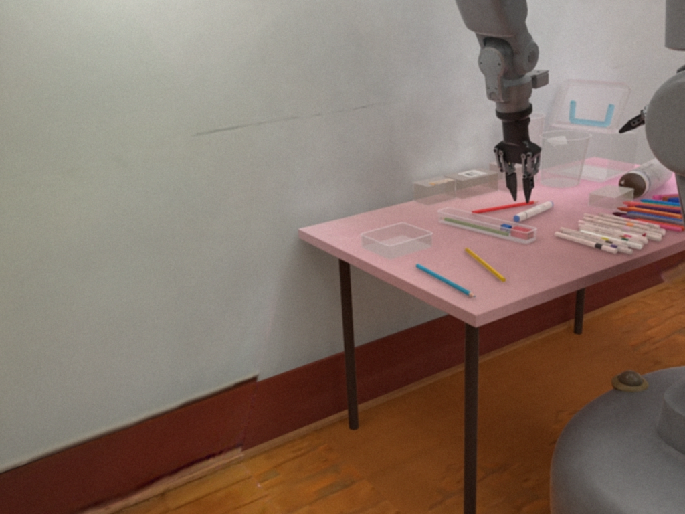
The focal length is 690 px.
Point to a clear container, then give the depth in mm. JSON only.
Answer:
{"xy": [571, 154], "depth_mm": 1596}

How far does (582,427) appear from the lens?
114.6cm

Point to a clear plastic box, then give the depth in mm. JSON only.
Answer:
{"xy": [392, 241], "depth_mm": 1350}

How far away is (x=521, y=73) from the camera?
125.0 centimetres

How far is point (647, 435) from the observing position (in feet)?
3.607

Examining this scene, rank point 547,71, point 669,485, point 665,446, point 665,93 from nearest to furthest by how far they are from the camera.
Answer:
point 665,93 < point 669,485 < point 665,446 < point 547,71

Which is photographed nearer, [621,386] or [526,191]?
[621,386]

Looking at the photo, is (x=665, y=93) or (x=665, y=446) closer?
(x=665, y=93)

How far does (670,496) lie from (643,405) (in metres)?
0.232

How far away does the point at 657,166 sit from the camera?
155.6cm

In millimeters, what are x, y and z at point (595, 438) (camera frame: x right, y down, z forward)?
(409, 292, 1112)

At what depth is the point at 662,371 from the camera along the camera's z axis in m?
1.292

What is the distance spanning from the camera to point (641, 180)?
1.613 meters

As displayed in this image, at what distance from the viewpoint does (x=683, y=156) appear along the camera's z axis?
35.90 inches

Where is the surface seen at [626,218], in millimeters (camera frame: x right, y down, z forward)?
(558, -76, 1352)

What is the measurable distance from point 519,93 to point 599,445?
2.063 feet

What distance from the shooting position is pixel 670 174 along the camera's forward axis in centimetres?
159.2

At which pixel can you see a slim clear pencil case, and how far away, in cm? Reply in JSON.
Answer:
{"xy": [460, 216], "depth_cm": 144.4}

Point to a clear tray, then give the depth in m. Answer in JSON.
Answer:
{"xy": [601, 198], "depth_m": 1.469}

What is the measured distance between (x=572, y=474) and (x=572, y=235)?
1.478 ft

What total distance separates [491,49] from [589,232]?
0.392 metres
